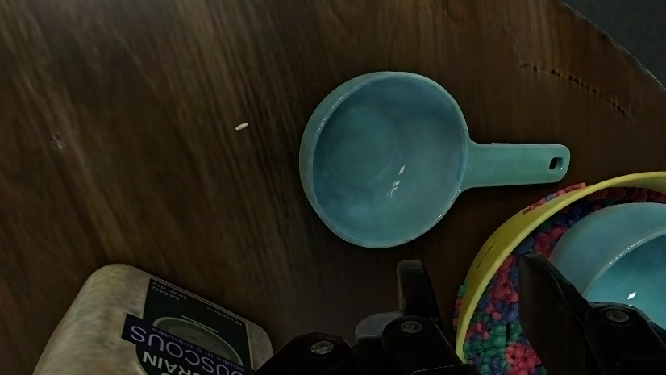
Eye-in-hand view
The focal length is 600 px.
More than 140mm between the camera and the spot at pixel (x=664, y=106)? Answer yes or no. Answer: Yes
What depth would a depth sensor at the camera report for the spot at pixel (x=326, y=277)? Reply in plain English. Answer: I'd say 321mm.
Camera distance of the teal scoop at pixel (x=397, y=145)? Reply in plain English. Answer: Roughly 305mm from the viewpoint.
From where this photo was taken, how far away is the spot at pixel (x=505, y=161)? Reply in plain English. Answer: The spot at pixel (x=505, y=161) sits about 297mm away.
